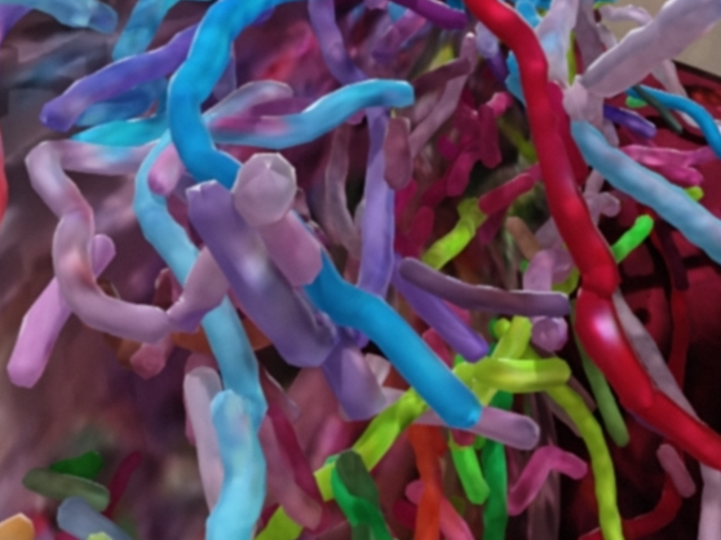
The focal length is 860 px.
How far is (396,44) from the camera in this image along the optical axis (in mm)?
177

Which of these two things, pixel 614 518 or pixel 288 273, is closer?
pixel 288 273

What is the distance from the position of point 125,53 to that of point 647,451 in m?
0.190

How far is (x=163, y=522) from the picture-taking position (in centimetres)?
15.7

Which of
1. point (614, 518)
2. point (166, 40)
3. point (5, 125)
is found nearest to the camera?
point (5, 125)

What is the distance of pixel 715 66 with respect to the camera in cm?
35.6

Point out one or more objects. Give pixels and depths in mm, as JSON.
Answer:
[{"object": "pale lavender strand", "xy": [688, 5], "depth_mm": 119}, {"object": "light blue strand", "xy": [679, 212], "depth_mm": 173}]

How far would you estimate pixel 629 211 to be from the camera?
0.310 m

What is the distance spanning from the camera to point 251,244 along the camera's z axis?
0.081m

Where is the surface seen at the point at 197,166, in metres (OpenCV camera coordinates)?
(-0.022, -0.014, 0.114)

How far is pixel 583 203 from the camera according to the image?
14.8 cm

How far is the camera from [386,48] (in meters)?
0.174

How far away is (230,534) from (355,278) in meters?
0.084

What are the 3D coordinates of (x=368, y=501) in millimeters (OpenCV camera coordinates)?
(1, 37, 142)

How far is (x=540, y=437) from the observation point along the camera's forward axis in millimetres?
238

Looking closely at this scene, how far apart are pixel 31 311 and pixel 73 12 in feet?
0.176

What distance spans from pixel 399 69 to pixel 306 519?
0.128 meters

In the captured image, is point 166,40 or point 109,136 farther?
point 166,40
